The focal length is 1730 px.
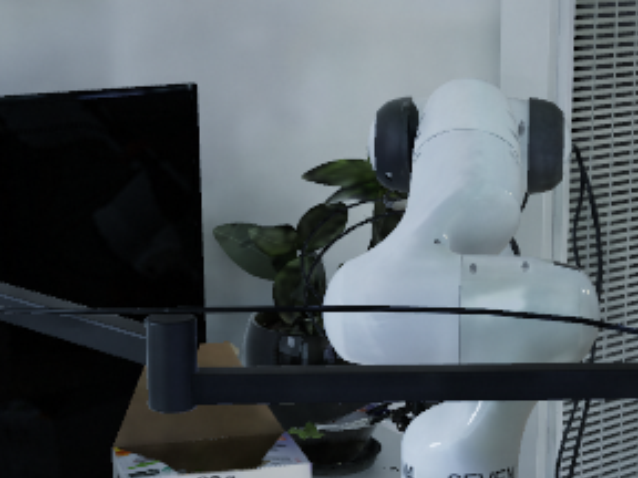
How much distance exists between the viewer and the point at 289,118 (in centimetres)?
284.8

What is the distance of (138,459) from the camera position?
2305 millimetres

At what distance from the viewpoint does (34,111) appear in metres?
2.328

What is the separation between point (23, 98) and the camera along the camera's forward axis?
231.6cm

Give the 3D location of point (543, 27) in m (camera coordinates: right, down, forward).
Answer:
(0.393, -0.370, 3.016)

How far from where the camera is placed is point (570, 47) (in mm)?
3016

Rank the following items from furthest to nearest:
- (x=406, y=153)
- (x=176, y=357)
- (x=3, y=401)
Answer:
(x=3, y=401) > (x=406, y=153) > (x=176, y=357)

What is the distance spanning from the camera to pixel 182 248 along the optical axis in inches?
98.05

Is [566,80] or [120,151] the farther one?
[566,80]

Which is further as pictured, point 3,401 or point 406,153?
point 3,401

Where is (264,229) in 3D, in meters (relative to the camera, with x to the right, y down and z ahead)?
(-0.081, -0.015, 2.593)

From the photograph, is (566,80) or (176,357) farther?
(566,80)

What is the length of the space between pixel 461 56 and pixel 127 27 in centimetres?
68.3

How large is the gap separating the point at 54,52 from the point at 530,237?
3.210 feet

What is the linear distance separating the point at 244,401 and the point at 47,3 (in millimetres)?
1687

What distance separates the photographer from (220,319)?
2.830 m

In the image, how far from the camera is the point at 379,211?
2569 mm

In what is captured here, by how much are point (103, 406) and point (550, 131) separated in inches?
35.44

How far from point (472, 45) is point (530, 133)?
1.265 m

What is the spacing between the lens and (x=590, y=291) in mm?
1569

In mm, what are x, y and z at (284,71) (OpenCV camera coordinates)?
(-56, -272, 2828)

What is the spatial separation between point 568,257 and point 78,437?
106.2 cm

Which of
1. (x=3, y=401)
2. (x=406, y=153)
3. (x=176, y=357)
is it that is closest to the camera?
(x=176, y=357)
